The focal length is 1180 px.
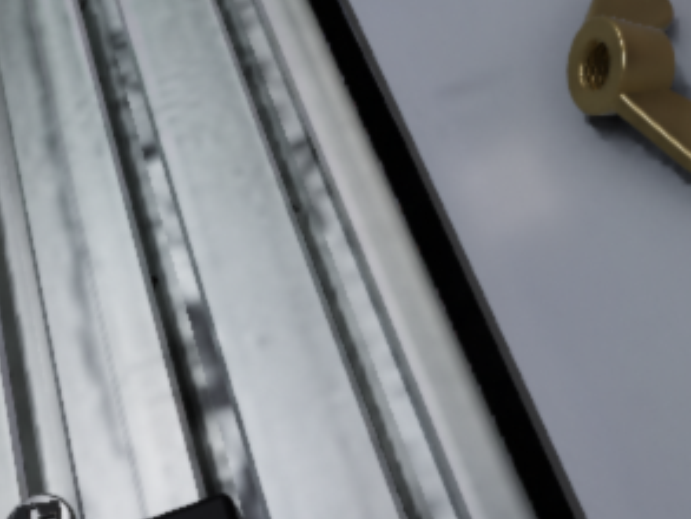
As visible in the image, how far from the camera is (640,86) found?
206 millimetres

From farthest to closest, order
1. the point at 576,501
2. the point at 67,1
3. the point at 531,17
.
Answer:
the point at 67,1
the point at 531,17
the point at 576,501

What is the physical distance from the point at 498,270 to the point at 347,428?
0.123ft

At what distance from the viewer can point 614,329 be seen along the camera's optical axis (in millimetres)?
199

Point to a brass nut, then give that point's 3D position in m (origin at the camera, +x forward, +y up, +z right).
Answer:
(635, 20), at (0.220, 0.044, 0.053)

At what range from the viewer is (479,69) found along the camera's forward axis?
0.231 meters

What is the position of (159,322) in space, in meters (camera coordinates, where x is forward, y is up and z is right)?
(0.218, -0.012, -0.034)

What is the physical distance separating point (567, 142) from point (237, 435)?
80 millimetres

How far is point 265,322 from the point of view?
213 millimetres

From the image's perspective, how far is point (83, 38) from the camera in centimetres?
25.8

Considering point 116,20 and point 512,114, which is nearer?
point 512,114

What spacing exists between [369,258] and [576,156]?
1.64 inches

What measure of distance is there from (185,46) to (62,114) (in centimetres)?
3.0

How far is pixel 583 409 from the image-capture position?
19.3 cm

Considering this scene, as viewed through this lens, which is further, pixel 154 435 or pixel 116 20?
pixel 116 20

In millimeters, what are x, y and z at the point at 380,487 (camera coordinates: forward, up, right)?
(195, -36, 5)

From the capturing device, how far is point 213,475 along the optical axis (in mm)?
210

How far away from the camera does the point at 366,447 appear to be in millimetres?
198
